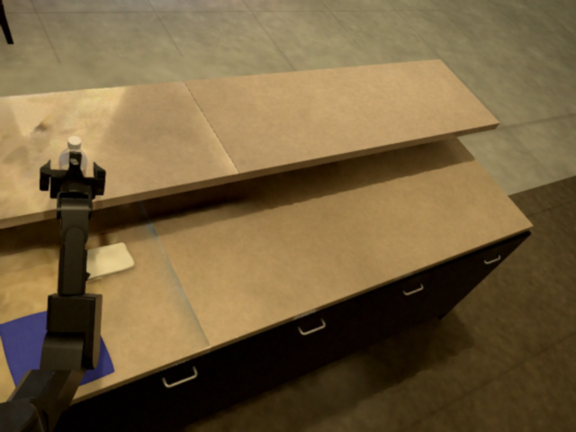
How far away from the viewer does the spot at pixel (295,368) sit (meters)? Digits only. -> 2.33
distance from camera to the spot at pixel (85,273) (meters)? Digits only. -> 1.26
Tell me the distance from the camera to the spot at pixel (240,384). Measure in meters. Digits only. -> 2.11
